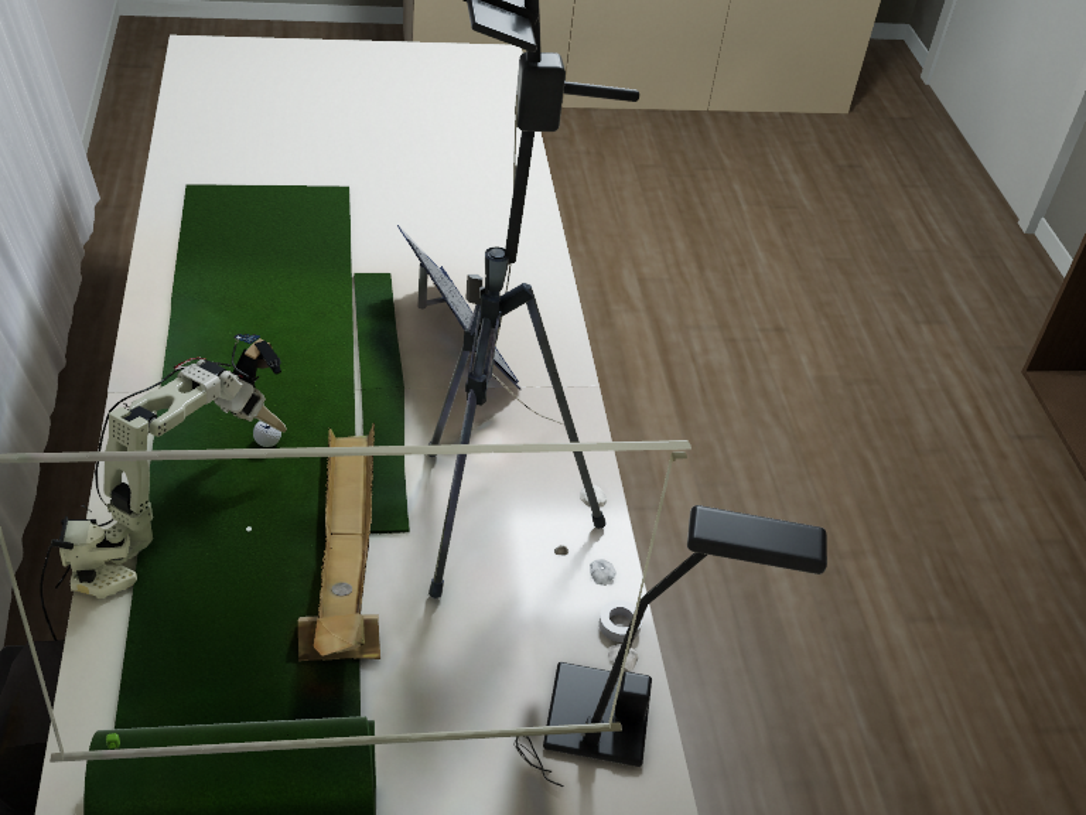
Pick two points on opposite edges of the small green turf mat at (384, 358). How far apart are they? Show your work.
True size ≈ 6.8 cm
Edges: (359, 360), (399, 358)
Size in the image = √((399 - 359)² + (360 - 358)²) = 40 px
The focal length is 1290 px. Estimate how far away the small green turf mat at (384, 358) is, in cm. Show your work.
Distance from the camera = focal length × true size / size in the image = 1290 × 6.8 / 40 = 219.3 cm
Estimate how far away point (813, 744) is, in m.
2.572
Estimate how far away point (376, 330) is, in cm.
223.3
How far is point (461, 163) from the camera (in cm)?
265.5
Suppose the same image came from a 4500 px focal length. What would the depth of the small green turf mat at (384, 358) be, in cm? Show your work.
Distance from the camera = focal length × true size / size in the image = 4500 × 6.8 / 40 = 765.0 cm
